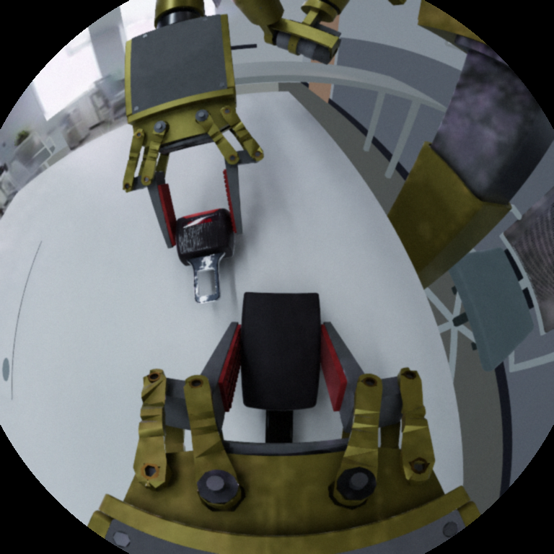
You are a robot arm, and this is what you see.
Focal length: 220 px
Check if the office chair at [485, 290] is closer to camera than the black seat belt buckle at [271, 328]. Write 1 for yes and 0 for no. 0
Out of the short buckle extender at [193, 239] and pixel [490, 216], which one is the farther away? pixel [490, 216]
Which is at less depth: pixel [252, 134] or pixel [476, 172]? pixel [476, 172]
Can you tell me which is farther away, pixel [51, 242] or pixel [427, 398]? pixel [51, 242]
